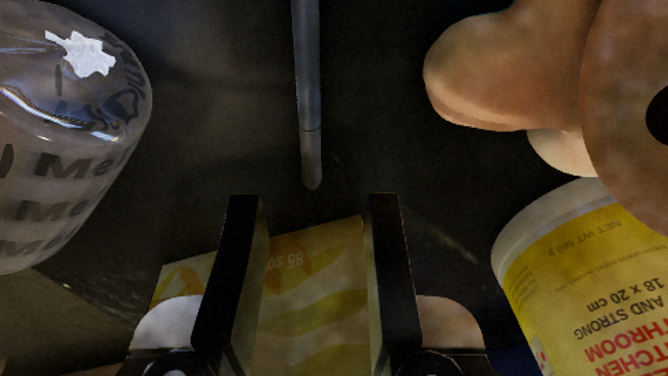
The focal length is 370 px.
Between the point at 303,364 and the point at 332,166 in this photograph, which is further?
the point at 332,166

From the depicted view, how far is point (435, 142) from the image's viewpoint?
0.161 m

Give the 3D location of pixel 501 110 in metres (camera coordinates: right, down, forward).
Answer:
(0.055, -0.025, 0.121)

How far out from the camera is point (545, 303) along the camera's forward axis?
173 millimetres

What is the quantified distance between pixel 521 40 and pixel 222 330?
0.104m

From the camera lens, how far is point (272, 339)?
0.504 ft

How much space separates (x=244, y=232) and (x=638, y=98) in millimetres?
84

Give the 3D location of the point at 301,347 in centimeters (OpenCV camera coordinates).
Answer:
(-1.3, 6.5, 14.8)

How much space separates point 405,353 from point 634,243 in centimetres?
14.4

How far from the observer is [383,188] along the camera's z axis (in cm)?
17.8

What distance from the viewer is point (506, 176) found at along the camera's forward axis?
181 mm

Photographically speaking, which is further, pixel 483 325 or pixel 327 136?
pixel 483 325

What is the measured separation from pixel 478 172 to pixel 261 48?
0.115 m

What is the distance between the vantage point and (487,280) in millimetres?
255

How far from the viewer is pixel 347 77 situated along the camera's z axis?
134mm

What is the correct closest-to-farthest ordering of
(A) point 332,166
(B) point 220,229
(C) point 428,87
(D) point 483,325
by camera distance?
1. (C) point 428,87
2. (A) point 332,166
3. (B) point 220,229
4. (D) point 483,325

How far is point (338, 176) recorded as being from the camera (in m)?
0.169
